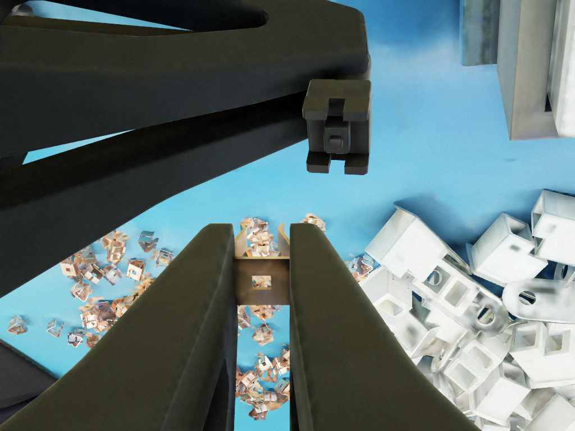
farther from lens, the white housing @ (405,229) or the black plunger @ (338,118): white housing
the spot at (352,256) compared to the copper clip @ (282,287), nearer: copper clip @ (282,287)
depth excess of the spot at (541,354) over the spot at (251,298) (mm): 206
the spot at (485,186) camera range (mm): 280
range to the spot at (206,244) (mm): 69
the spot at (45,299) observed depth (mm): 368
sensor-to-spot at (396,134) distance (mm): 267
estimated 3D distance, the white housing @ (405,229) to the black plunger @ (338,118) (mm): 190
